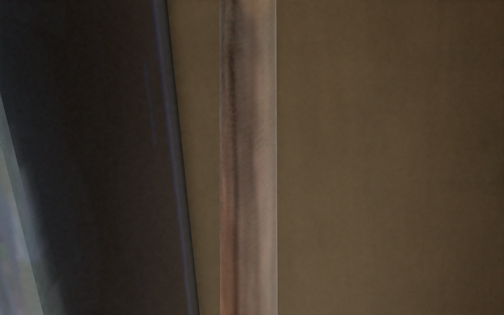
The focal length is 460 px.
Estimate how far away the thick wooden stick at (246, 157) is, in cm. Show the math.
True span ≈ 1.1 cm
Edges: (219, 157), (277, 157)
Apparent span = 277 − 219 = 58 px
Distance from the camera = focal length × true span ÷ apparent span = 460 × 1.1 ÷ 58 = 8.7 cm
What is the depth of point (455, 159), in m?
0.188
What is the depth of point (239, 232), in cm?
8.3
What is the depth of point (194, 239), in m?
0.208
